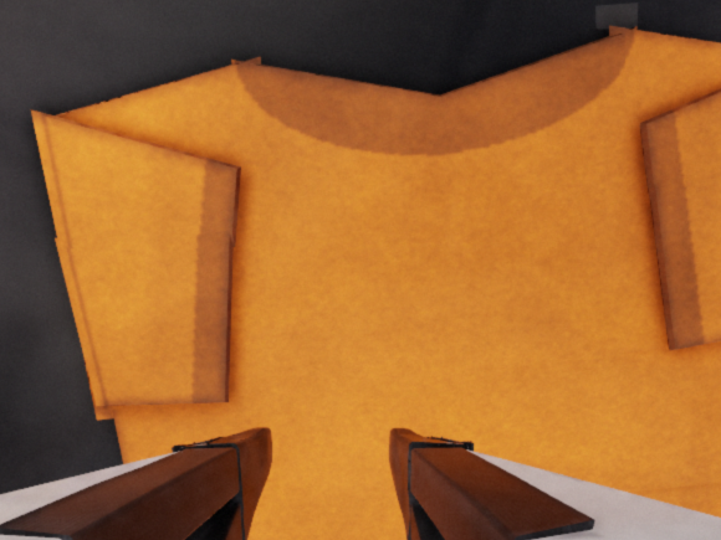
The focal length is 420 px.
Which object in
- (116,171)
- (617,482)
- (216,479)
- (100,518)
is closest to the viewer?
(100,518)

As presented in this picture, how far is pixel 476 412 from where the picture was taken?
19.9cm

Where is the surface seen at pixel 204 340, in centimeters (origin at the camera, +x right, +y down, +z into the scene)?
(-6.9, 3.2, 18.1)

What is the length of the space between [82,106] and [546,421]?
0.830 ft

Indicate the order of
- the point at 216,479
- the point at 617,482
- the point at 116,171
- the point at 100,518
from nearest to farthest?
1. the point at 100,518
2. the point at 216,479
3. the point at 116,171
4. the point at 617,482

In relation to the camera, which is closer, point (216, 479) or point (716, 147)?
point (216, 479)

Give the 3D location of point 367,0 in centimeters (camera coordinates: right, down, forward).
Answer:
(0.2, -11.1, 17.8)

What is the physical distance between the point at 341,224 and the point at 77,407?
15.1 centimetres

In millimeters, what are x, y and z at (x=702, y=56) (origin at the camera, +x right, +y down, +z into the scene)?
(147, -91, 185)

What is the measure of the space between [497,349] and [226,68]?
170mm

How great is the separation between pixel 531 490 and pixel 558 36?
0.194 meters

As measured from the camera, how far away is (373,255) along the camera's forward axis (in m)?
0.186

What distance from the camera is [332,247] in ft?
0.605

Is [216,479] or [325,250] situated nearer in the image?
[216,479]

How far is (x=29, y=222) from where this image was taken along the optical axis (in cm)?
18.0

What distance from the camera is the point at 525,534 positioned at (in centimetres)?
4.1

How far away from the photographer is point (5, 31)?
0.558 feet

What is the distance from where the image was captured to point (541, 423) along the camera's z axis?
0.663ft

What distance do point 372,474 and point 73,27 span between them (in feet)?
0.770

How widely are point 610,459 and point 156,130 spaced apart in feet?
0.863

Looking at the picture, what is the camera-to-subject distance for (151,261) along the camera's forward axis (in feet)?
0.577

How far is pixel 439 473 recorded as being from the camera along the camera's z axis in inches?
2.64

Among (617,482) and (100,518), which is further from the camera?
(617,482)
